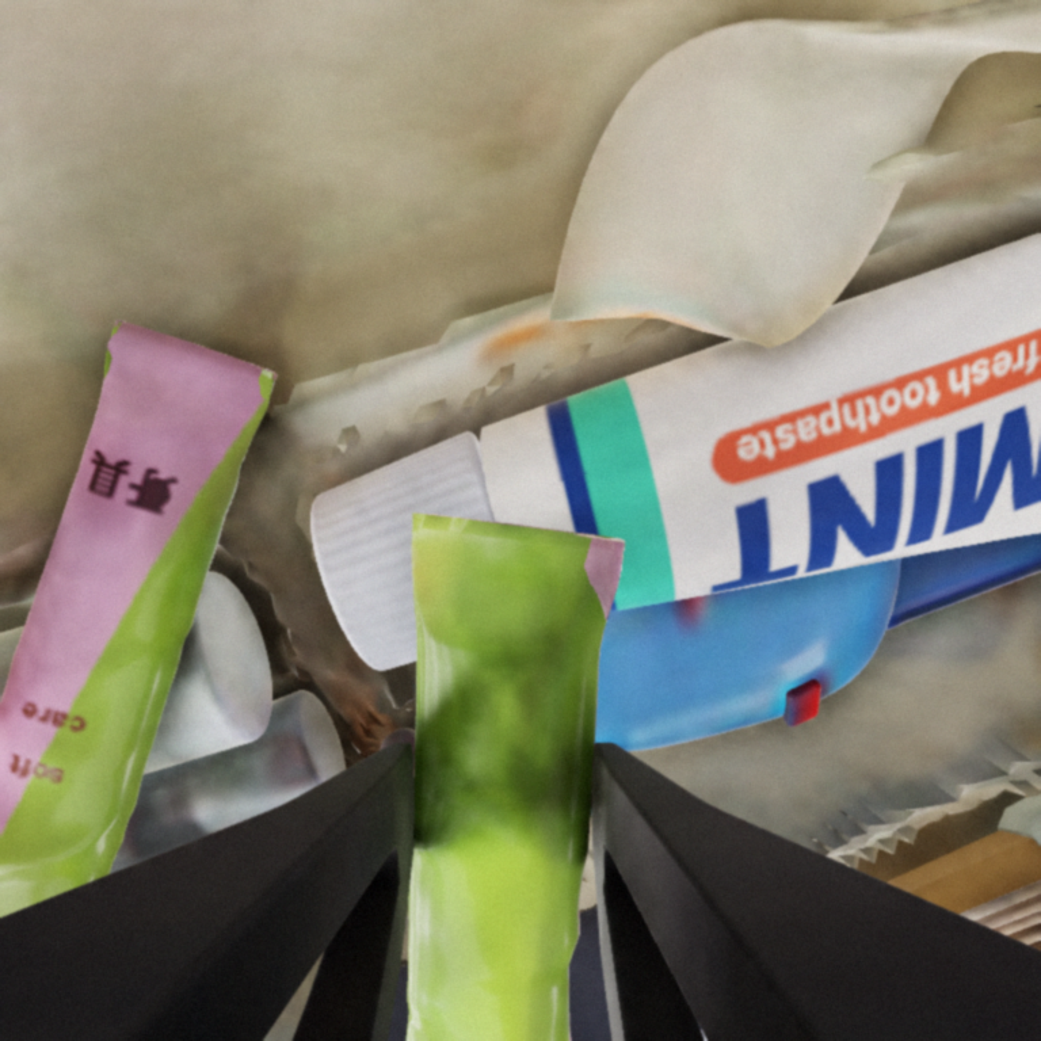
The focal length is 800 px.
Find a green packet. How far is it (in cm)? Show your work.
Location: (476, 712)
Opposite edges: (414, 776), (592, 779)
Apparent size = √((592 − 414)² + (779 − 776)²) = 178 px
True size ≈ 2.4 cm
Distance = focal length × true size ÷ apparent size = 800 × 2.4 ÷ 178 = 10.8 cm
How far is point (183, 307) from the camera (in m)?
0.147
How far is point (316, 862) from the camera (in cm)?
6.3
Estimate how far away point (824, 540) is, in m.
0.136
